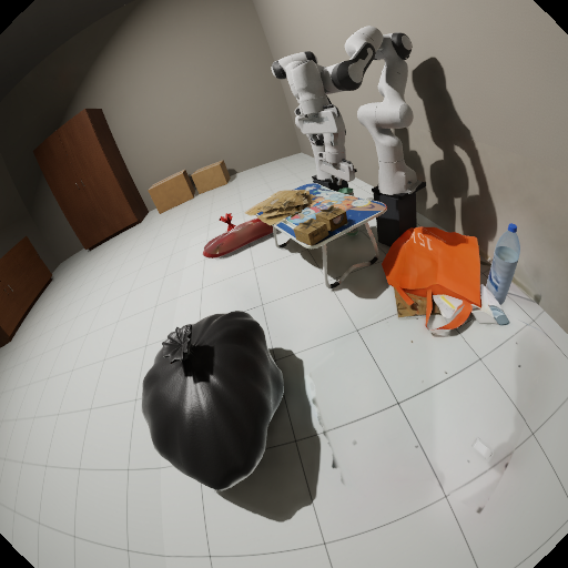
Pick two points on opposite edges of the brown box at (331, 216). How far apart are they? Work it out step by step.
Physical size: about 8.3 cm
Edge pixels: (327, 208), (338, 228)
Apparent size = sqrt((338 - 327)^2 + (228 - 208)^2) = 23 px
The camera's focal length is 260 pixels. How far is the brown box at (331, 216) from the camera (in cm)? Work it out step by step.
Depth = focal length * physical size / apparent size = 260 * 8.3 / 23 = 93.8 cm
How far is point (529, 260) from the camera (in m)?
0.65
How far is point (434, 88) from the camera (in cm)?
75.0
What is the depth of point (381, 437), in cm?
56.7
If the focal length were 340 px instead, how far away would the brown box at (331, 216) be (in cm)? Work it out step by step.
Depth = focal length * physical size / apparent size = 340 * 8.3 / 23 = 122.7 cm
